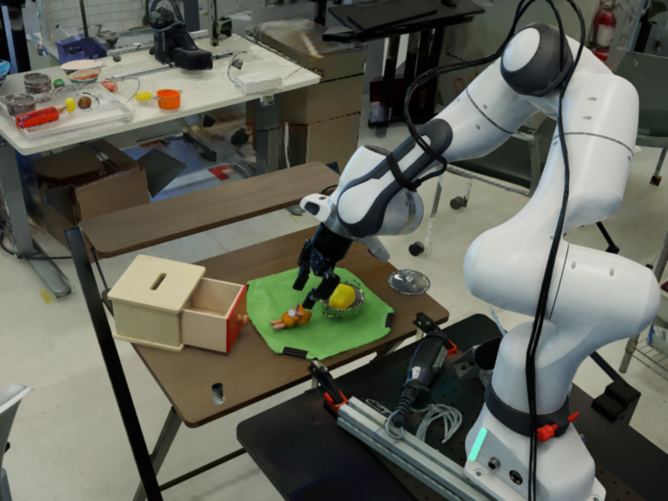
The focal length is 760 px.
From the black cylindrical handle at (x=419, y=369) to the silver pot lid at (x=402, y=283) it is 1.4 feet.
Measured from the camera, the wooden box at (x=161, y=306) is 4.7 feet away.
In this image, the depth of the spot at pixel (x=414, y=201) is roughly 4.5 feet.
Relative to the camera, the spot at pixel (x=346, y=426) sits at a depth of 4.2 feet.
